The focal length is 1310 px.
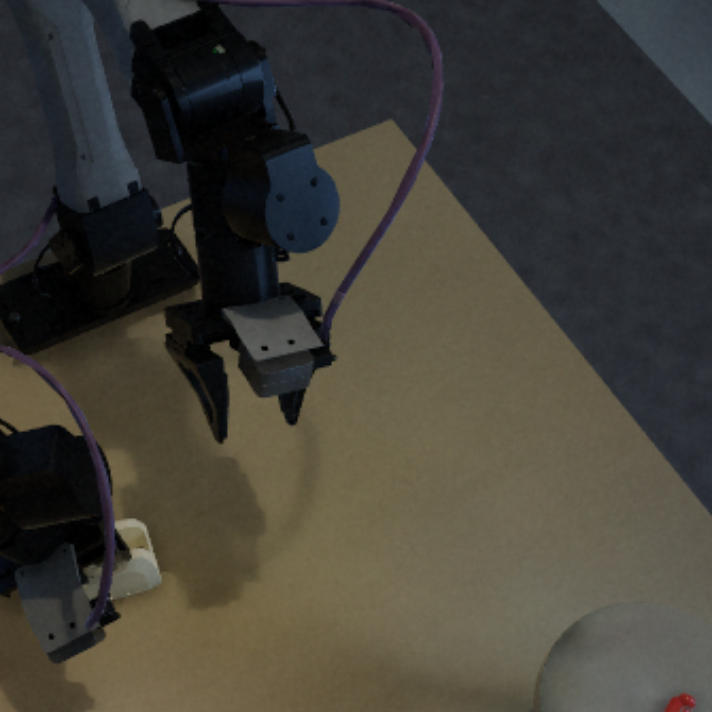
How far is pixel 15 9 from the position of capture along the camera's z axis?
1064 mm

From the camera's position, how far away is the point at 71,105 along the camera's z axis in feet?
3.585

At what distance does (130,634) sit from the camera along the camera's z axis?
3.647 feet

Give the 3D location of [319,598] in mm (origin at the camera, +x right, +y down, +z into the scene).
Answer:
(-32, 218, 1164)

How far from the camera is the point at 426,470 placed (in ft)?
4.135

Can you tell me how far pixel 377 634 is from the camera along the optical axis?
1.154m

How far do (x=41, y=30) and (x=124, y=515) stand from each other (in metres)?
0.417

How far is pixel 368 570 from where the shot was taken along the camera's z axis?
1.189 meters

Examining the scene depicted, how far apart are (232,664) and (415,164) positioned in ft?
1.610

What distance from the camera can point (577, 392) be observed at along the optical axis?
1.344 m

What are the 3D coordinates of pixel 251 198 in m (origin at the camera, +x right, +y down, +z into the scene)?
(-0.068, -0.100, 0.863)

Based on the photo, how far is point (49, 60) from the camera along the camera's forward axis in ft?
3.517

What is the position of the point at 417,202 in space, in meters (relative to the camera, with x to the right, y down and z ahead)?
(0.064, -0.161, 1.450)

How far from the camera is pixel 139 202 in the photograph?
1155mm

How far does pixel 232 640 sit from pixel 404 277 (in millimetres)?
450
